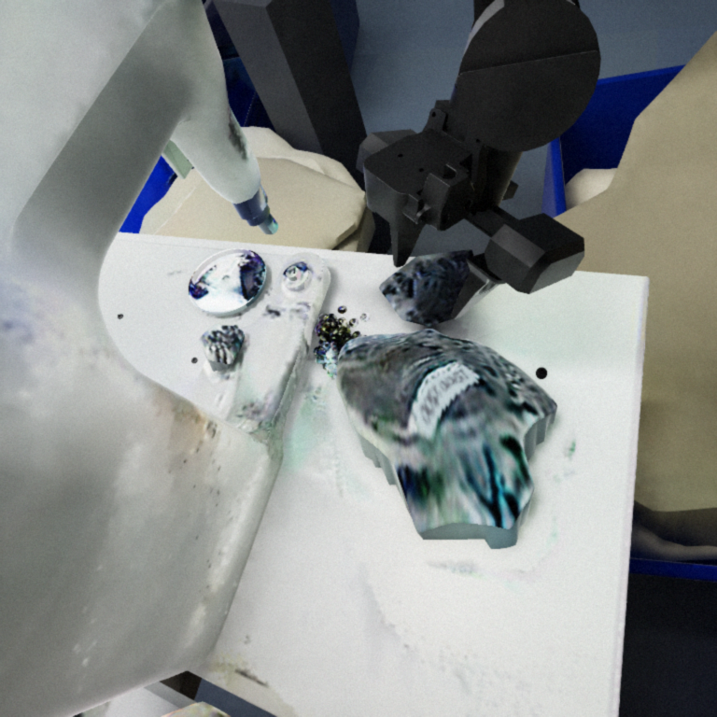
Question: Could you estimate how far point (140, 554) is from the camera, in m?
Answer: around 0.242 m

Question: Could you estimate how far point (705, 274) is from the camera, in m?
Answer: around 0.625 m

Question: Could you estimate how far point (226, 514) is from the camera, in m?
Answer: around 0.318 m

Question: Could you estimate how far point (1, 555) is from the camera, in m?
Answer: around 0.169 m

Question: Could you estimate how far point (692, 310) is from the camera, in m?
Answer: around 0.608 m

